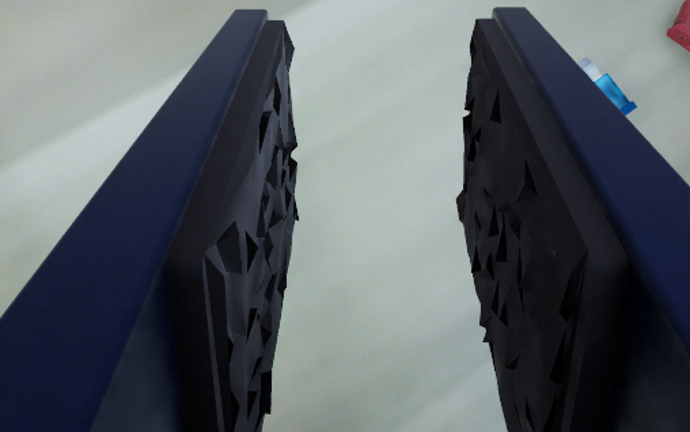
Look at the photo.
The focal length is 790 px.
what depth is the spot at 668,25 at
Round it. Tell me briefly.
Its depth is about 9 inches.
Which is closest to the camera between the spot at 262,376 and the spot at 31,216? Tell me briefly.
The spot at 262,376 is nearer the lens.
Estimate the real-world distance between the spot at 253,78 and the spot at 465,351. Round it. Tell me briefly.
Looks like 6 inches.
